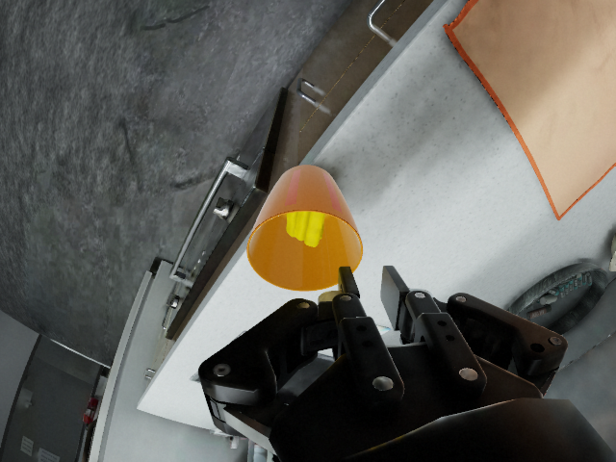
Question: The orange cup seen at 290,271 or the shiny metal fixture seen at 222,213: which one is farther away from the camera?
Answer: The more distant is the shiny metal fixture.

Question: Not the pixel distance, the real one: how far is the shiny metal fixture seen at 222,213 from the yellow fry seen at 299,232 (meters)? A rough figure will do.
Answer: Around 0.30 m, point to point.

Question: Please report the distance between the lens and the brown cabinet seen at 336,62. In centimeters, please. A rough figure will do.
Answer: The brown cabinet seen at 336,62 sits about 43 cm away.

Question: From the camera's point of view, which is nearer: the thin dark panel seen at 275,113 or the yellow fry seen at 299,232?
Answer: The closer one is the yellow fry.

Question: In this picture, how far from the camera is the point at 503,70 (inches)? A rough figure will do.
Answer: About 7 in.

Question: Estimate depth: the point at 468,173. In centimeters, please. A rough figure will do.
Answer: Roughly 24 cm from the viewpoint.

